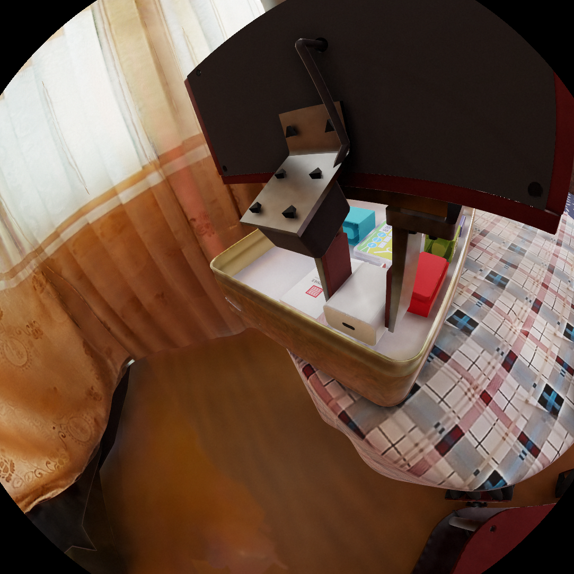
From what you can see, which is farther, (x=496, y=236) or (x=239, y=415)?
(x=239, y=415)

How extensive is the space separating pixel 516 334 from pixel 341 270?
17.7 cm

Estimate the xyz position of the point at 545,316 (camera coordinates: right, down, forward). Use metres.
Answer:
(0.254, 0.028, 0.132)

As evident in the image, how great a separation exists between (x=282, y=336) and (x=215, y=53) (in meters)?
0.185

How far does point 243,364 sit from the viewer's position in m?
0.863

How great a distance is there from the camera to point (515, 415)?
9.5cm

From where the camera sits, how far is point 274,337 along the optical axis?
7.79 inches

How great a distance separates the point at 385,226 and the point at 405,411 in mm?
196

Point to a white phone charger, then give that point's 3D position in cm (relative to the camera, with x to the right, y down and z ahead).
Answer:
(365, 315), at (4.3, 1.5, 12.5)

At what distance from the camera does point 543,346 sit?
0.117 m

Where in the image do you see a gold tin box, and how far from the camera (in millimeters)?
[391,386], 115 millimeters

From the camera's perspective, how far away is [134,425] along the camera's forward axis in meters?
0.730

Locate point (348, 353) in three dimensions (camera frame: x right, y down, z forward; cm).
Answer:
(3.4, 3.7, 12.5)

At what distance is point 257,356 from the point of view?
87.6cm

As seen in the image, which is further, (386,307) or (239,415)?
(239,415)

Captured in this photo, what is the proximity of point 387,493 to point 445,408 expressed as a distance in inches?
22.08

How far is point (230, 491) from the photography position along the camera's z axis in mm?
508

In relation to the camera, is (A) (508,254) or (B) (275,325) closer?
(B) (275,325)

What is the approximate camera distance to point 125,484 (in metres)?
0.526
